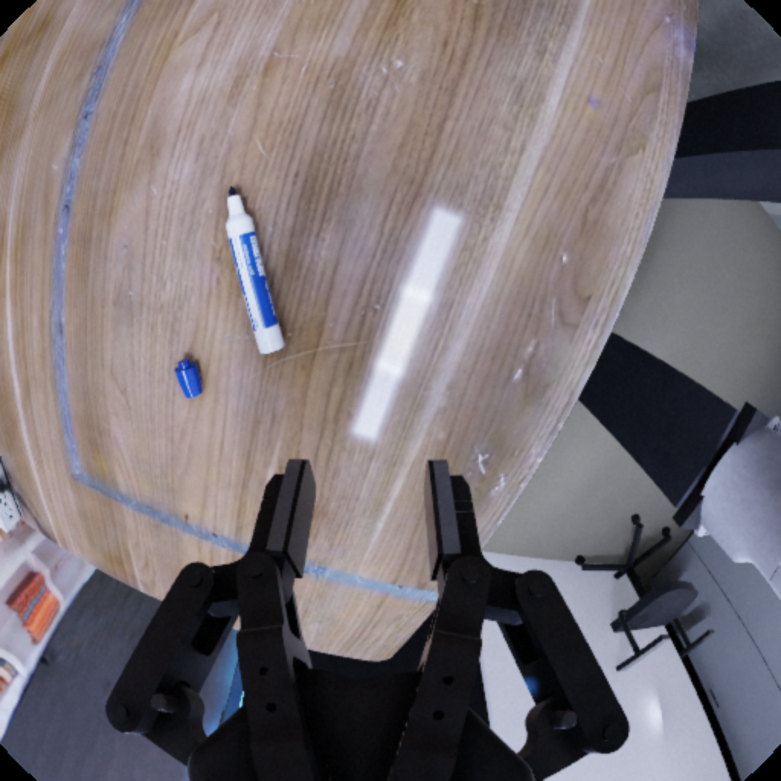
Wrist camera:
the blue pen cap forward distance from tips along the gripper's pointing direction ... 11.5 centimetres.
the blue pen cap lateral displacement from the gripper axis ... Left by 14.5 centimetres.
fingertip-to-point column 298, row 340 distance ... 15.3 centimetres.
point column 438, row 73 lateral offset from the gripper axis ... Right by 3.9 centimetres.
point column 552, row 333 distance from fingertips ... 19.1 centimetres.
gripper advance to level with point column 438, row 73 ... 19.0 centimetres.
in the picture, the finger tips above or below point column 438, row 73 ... Below.
